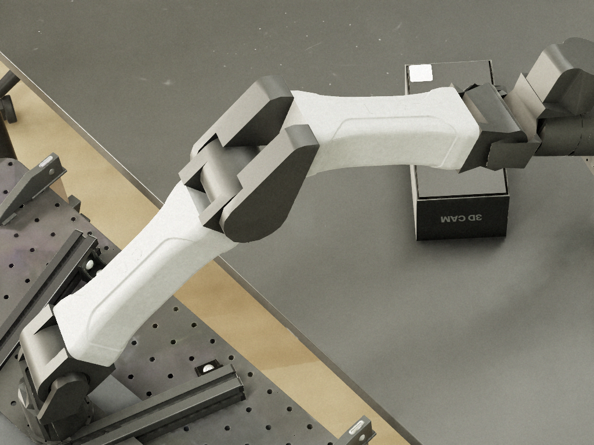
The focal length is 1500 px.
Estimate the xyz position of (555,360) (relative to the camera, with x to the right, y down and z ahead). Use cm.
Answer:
(27.1, 14.5, 157.1)

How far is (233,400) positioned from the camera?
1.546 metres

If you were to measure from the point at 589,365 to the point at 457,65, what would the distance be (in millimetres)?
387

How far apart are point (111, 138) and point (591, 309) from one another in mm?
601

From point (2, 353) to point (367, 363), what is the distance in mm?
386

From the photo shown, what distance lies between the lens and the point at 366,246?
1673mm

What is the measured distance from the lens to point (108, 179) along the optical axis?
8.853 ft

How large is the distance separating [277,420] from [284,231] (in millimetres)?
247

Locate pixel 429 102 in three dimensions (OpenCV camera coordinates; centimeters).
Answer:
(12.3, -11.1, 138.2)

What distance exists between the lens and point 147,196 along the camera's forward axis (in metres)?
1.756

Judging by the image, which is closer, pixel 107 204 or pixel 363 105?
pixel 363 105

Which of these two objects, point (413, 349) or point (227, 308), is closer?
point (413, 349)

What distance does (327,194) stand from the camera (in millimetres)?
1720

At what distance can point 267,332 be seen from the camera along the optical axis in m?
2.484

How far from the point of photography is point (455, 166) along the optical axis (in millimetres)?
1404

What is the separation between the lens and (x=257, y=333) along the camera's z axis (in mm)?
2483

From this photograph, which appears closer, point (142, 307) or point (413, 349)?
point (142, 307)

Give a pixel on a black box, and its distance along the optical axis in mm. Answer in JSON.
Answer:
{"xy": [465, 226], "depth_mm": 1651}
